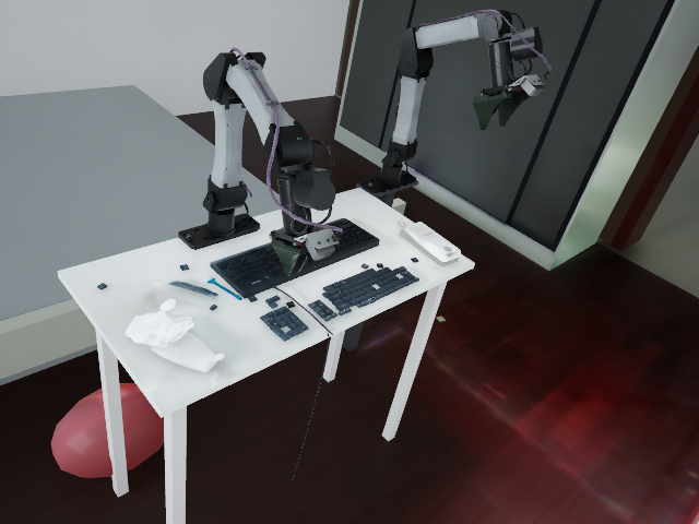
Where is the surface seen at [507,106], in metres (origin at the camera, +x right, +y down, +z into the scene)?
(0.423, -0.417, 1.514)

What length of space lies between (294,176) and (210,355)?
366 millimetres

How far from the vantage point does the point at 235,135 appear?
1232 mm

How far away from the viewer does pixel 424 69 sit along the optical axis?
1582 millimetres

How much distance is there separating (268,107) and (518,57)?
69.3 centimetres

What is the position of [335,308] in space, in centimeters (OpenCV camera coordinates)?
(-3.0, 10.2, 124.4)

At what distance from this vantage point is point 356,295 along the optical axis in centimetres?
128.9

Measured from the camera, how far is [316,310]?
1.22 metres

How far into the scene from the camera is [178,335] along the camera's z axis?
1015 millimetres

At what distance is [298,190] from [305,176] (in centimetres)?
2.9

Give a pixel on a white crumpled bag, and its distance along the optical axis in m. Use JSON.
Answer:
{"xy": [167, 330], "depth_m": 1.047}

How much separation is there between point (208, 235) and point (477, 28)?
2.772ft

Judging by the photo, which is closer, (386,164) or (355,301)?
(355,301)

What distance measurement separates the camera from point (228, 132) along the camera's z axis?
122.0cm

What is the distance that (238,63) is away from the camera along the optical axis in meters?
1.10

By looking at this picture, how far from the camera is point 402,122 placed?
1659 mm

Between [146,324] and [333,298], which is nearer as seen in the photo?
[146,324]

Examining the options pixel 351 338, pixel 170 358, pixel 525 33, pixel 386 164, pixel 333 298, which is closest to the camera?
pixel 170 358
